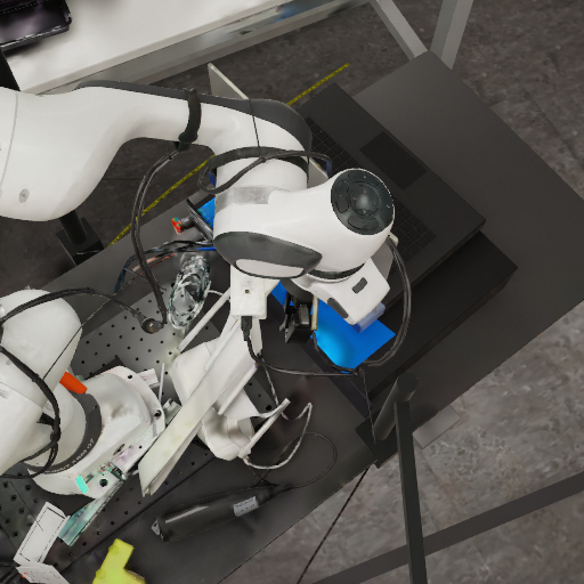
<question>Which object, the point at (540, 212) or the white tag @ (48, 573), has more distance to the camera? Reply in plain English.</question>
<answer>It's the point at (540, 212).</answer>
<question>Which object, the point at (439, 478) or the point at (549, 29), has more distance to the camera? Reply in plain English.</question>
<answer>It's the point at (549, 29).</answer>
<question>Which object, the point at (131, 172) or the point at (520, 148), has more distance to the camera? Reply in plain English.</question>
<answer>It's the point at (131, 172).</answer>
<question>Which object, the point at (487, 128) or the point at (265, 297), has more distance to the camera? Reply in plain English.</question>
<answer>It's the point at (487, 128).</answer>
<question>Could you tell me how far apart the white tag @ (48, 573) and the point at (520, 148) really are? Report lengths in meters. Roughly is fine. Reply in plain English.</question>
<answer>They're about 1.1 metres apart.</answer>
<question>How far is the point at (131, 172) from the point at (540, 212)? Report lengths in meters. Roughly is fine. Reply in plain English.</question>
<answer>Straight line: 1.3 metres.</answer>
